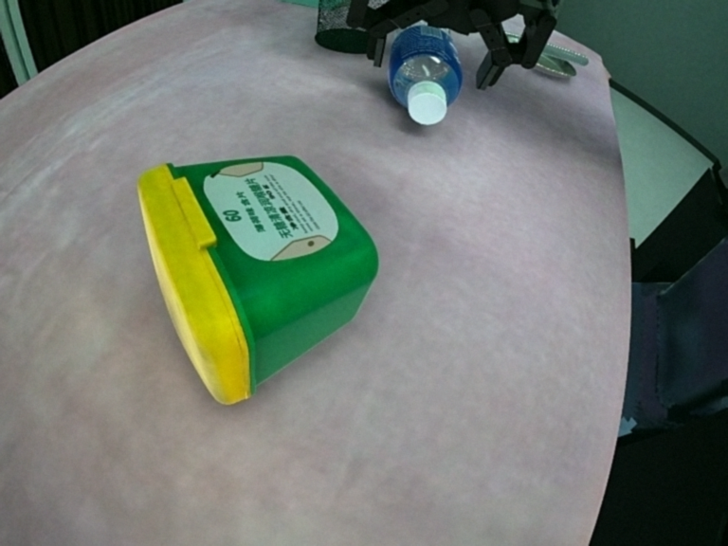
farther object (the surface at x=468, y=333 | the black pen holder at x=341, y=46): the black pen holder at x=341, y=46
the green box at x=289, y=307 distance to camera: 11 cm
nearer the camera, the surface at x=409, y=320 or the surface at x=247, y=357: the surface at x=247, y=357
